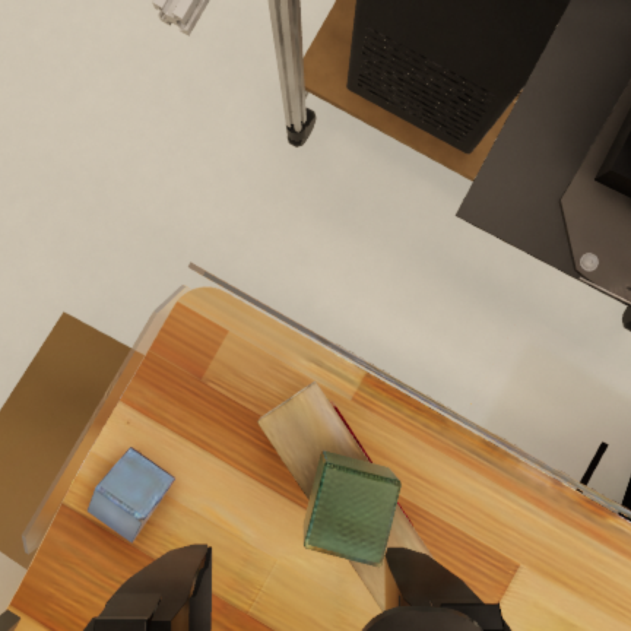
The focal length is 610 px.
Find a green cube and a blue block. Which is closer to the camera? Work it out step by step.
Green cube: pixel (345, 510), depth ≈ 21.2 cm
Blue block: pixel (132, 492), depth ≈ 30.3 cm
Depths: 21.2 < 30.3
Closer to the camera: green cube
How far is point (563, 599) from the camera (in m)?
0.311
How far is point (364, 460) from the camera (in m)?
0.241
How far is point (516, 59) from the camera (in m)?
0.473
